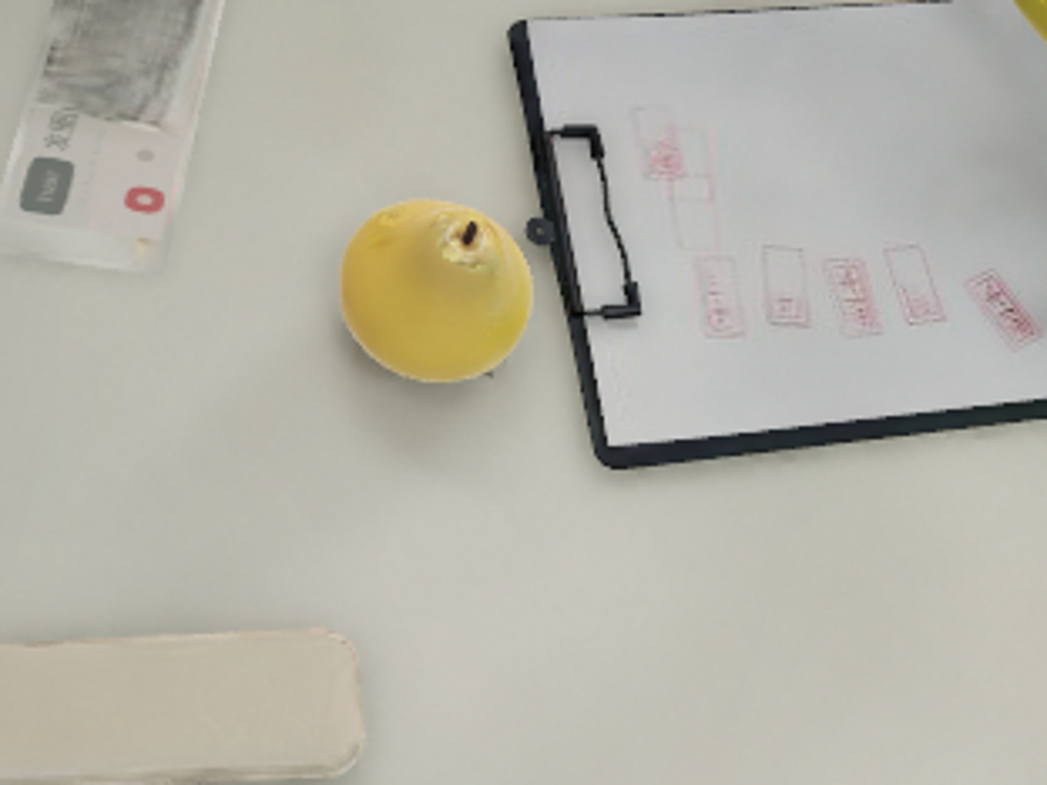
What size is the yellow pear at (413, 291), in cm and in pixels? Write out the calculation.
True size ~ 7.5 cm
Opposite edges: (339, 291), (533, 291)
Size in the image = 533 - 339 = 194 px
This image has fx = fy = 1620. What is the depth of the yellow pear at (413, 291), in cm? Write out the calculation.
Depth = focal length * true size / size in the image = 1620 * 7.5 / 194 = 62.6 cm
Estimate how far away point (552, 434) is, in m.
0.66
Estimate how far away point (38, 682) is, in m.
0.55
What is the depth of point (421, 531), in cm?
62.8
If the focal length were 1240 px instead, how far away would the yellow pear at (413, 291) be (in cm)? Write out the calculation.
Depth = focal length * true size / size in the image = 1240 * 7.5 / 194 = 47.9 cm
